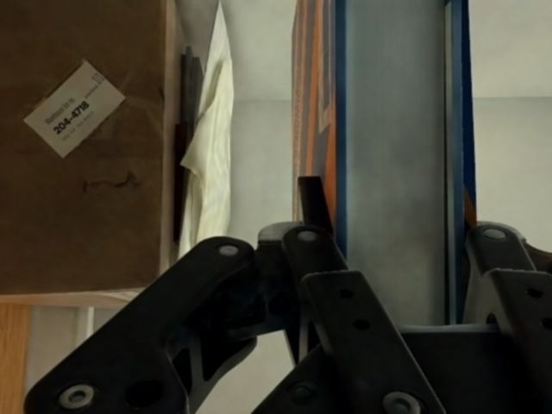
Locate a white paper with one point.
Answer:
[211,159]

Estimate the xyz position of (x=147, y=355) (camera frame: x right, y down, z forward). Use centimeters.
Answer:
(-2.1, 2.4, 8.9)

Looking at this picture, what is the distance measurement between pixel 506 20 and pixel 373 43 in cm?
38.0

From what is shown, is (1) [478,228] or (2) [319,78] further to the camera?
(2) [319,78]

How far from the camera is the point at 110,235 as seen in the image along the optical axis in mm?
331

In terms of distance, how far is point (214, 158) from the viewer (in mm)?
465

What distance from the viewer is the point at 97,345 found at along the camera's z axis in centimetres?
9.1

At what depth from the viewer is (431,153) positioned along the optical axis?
0.134 m

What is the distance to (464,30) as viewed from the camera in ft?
0.438

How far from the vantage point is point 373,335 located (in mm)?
86

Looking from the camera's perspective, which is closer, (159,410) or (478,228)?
(159,410)

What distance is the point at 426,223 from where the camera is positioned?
134mm

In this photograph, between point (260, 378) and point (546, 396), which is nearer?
point (546, 396)

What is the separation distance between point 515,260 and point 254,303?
57 millimetres

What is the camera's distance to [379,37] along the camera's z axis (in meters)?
0.132

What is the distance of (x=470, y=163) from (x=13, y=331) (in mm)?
478

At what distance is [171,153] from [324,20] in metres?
0.245

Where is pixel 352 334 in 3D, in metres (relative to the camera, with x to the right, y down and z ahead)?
(0.012, 0.020, 0.087)
